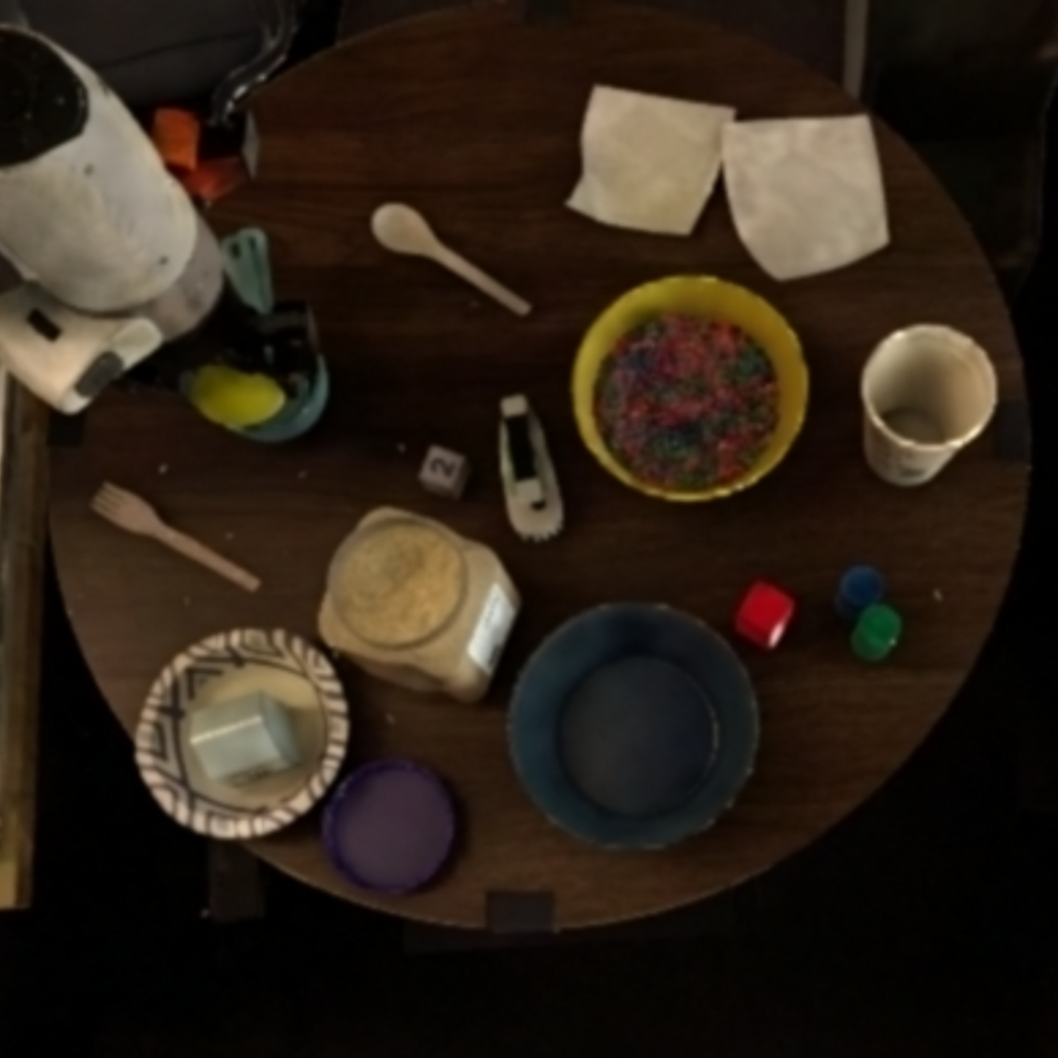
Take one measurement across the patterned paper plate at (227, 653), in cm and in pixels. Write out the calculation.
Real span ≈ 15.0 cm
Endpoints: (137, 733), (345, 733)
Span in the image = 345 - 137 = 208 px
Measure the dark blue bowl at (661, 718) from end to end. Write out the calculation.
Real span ≈ 17.5 cm
Endpoints: (507, 726), (758, 726)
Span in the image = 758 - 507 = 251 px
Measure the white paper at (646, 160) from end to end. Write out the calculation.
Real span ≈ 11.3 cm
Endpoints: (583, 145), (715, 177)
Span in the image = √((715 - 583)² + (177 - 145)²) = 136 px
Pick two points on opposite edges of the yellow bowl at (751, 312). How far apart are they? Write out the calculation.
Real span ≈ 17.4 cm
Endpoints: (573, 388), (807, 388)
Span in the image = 807 - 573 = 234 px
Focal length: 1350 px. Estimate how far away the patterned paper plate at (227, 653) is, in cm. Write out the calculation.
Distance from the camera = focal length · real span / span in the image = 1350 · 15.0 / 208 = 97.4 cm
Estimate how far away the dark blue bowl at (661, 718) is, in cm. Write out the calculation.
Distance from the camera = focal length · real span / span in the image = 1350 · 17.5 / 251 = 94.1 cm
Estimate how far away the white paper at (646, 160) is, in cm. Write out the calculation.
Distance from the camera = focal length · real span / span in the image = 1350 · 11.3 / 136 = 112.2 cm
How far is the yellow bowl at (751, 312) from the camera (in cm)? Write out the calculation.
Distance from the camera = focal length · real span / span in the image = 1350 · 17.4 / 234 = 100.4 cm
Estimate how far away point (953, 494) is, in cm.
104.3
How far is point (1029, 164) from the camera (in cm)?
162.1
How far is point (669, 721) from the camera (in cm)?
99.9
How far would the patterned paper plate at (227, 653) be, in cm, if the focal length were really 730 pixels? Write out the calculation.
Distance from the camera = focal length · real span / span in the image = 730 · 15.0 / 208 = 52.6 cm
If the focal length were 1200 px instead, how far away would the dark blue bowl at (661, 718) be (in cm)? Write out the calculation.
Distance from the camera = focal length · real span / span in the image = 1200 · 17.5 / 251 = 83.7 cm
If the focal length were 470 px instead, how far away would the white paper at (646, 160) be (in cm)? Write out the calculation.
Distance from the camera = focal length · real span / span in the image = 470 · 11.3 / 136 = 39.1 cm
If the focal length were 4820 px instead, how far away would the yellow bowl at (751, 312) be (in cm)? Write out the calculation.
Distance from the camera = focal length · real span / span in the image = 4820 · 17.4 / 234 = 358.4 cm
